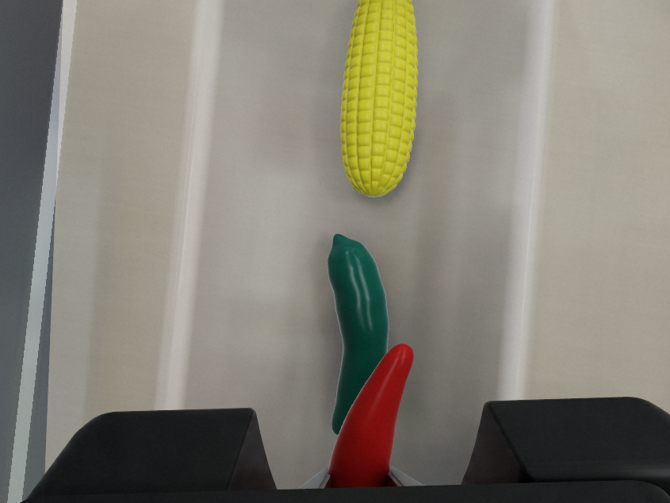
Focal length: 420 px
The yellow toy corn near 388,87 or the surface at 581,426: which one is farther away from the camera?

The yellow toy corn near 388,87.

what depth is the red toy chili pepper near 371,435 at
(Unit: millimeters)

About 125 millimeters.

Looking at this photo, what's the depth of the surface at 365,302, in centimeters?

About 16.6 centimeters.

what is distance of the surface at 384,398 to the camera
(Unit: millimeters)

About 124 millimeters.

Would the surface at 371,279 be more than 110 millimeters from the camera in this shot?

Yes.

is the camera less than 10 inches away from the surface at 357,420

Yes.

